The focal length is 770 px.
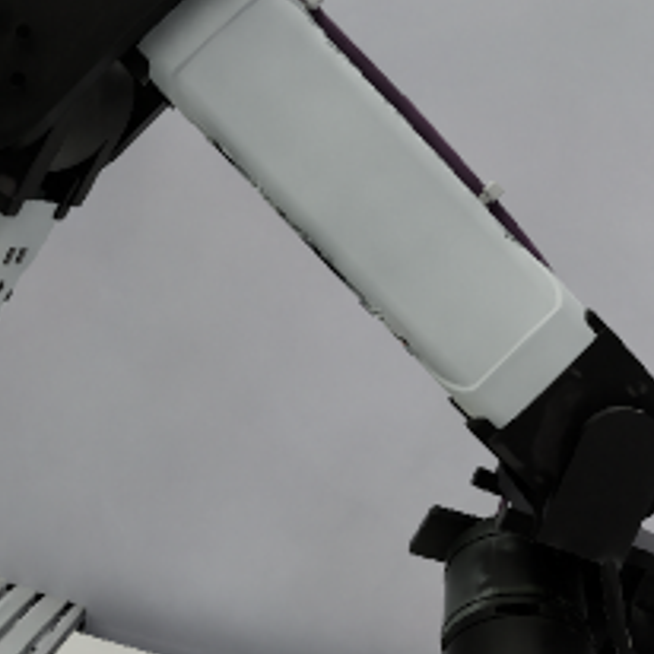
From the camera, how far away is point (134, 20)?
0.228 metres

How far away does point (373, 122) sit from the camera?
248 mm

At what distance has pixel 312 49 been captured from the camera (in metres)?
0.245

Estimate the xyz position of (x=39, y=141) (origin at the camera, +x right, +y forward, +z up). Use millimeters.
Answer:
(-98, 243, 61)

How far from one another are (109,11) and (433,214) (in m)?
0.127

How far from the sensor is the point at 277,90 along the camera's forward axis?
24.6 cm

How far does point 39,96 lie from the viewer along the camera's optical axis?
23.2 centimetres

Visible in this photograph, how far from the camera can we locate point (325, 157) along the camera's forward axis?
24.9cm

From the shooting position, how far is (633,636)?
0.852 ft

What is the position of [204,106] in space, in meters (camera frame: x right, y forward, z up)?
(-0.042, 0.247, 0.072)

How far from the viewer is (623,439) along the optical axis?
9.46 inches

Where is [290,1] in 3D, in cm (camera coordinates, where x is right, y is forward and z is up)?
(-1.6, 24.4, 10.9)

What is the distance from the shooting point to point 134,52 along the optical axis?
24.3 cm
